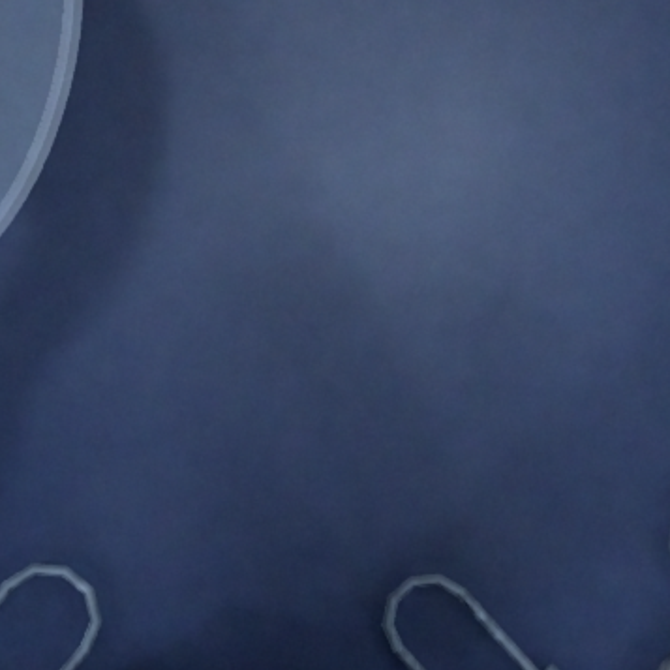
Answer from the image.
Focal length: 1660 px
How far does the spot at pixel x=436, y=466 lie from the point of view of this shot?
It's about 137 mm away.
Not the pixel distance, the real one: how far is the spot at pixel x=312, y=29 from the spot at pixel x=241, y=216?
Looks like 16 mm.
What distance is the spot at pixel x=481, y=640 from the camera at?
About 138 mm.
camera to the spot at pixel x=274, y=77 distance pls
Somewhere near 136 mm.
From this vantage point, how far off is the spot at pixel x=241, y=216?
I'd say 137 mm.
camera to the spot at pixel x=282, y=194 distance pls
It's roughly 137 mm from the lens.
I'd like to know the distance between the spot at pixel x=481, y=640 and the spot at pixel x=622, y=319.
Roughly 29 mm in a straight line.
